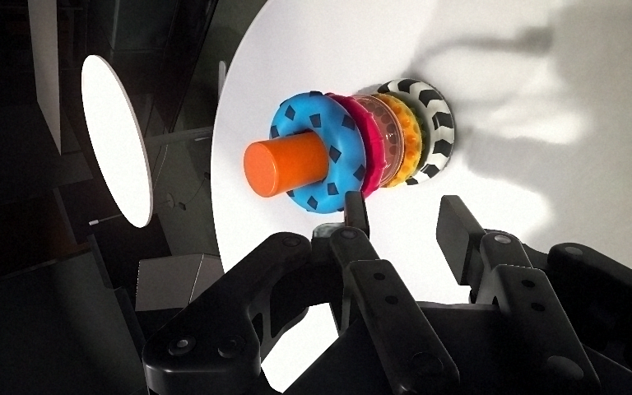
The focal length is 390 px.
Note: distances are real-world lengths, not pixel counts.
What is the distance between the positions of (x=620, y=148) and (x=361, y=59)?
24.9cm

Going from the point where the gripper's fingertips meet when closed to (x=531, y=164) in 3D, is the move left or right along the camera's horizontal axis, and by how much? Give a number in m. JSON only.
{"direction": "right", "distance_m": 0.142}

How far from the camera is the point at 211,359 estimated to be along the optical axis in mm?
76

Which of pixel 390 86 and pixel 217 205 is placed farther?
pixel 217 205

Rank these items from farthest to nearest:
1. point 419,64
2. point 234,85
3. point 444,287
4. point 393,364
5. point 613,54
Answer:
point 234,85, point 444,287, point 419,64, point 613,54, point 393,364

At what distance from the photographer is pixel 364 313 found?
89mm

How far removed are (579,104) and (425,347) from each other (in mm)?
291

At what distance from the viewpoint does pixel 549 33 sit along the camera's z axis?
289 mm

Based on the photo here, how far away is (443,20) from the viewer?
34.5cm

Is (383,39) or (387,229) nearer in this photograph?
(383,39)

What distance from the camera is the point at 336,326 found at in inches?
4.72

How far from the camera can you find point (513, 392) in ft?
0.242

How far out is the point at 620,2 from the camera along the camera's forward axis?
256 millimetres

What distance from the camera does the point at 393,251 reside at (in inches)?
18.36

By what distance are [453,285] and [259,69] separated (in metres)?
0.386

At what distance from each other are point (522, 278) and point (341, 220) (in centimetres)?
42.5

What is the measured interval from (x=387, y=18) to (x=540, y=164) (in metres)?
0.199

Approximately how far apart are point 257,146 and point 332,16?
24.1 cm

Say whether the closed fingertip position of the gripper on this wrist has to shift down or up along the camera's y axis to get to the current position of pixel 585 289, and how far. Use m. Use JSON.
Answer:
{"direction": "down", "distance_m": 0.023}

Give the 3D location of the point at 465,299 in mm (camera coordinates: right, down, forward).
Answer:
(157, 107, 411)

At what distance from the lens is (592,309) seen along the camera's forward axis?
0.385 ft

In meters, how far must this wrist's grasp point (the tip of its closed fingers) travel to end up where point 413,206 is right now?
0.266

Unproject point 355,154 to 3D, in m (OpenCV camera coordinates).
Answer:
(0.028, -0.030, 0.273)

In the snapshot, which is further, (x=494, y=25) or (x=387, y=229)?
(x=387, y=229)

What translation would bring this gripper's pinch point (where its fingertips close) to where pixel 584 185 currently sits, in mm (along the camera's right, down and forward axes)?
(170, -15, 130)

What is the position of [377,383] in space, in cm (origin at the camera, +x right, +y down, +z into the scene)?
(1.2, 3.6, 7.5)

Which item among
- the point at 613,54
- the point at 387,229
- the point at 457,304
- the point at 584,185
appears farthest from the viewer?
the point at 387,229
